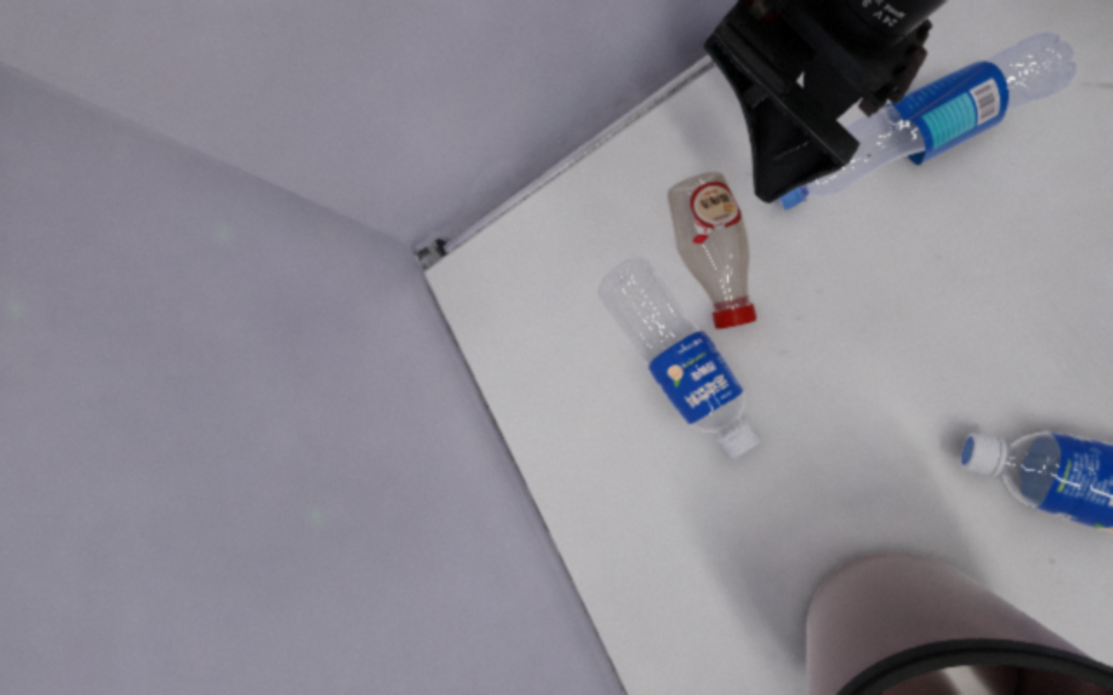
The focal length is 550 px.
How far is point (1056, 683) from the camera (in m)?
0.40
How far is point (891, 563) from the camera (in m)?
0.44
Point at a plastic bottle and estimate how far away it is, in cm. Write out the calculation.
Position in the image: (659, 317)
Edge pixels: (617, 264), (734, 435)
Size in the image = √((734 − 617)² + (435 − 264)²) = 207 px
True size ≈ 19.3 cm
Distance from the camera = focal length × true size / size in the image = 550 × 19.3 / 207 = 51.3 cm
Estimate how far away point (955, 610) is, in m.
0.32
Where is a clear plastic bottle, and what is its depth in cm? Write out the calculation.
Position in the image: (715, 266)
Edge pixels: (696, 175), (730, 314)
Size in the image = √((730 − 696)² + (314 − 175)²) = 143 px
True size ≈ 13.3 cm
Distance from the camera = focal length × true size / size in the image = 550 × 13.3 / 143 = 51.2 cm
